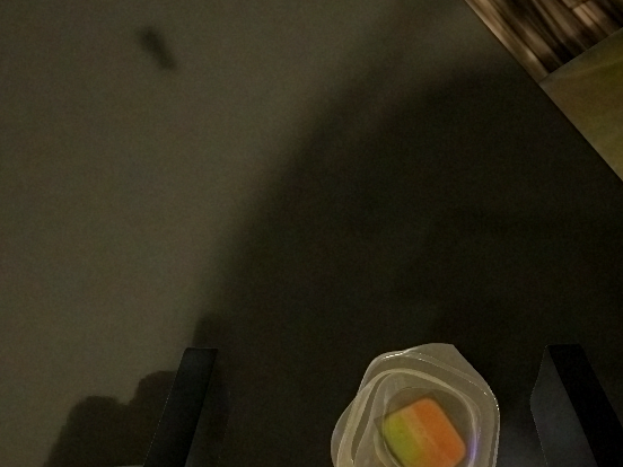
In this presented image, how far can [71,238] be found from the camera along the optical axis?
181 millimetres

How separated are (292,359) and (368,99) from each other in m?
0.10

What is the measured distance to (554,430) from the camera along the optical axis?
0.334 ft

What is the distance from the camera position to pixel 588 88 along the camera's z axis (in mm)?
283

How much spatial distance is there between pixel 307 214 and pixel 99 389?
85 millimetres

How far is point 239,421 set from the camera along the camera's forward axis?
0.516 ft

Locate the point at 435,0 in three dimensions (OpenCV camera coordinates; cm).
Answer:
(4.8, -9.1, 19.1)

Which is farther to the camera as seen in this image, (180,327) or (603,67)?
(603,67)

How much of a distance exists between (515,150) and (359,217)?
0.194ft

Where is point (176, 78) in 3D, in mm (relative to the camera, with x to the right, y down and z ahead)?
(-50, -59, 194)

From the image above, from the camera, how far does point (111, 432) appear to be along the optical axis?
161 millimetres

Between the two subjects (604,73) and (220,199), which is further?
(604,73)

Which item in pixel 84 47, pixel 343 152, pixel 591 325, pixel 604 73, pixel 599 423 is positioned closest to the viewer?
pixel 599 423

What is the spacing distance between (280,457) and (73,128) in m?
0.14

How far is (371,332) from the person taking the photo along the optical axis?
0.523 feet

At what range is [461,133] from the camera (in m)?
0.17

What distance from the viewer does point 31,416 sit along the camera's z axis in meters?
0.17

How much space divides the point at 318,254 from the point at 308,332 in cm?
2.5

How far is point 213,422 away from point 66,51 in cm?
16.4

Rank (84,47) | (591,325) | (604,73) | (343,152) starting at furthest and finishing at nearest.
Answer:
(604,73), (84,47), (343,152), (591,325)

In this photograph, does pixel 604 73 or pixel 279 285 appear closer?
pixel 279 285

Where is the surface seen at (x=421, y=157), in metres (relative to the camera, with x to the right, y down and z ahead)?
(0.039, -0.027, 0.174)

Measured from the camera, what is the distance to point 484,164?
6.69 inches
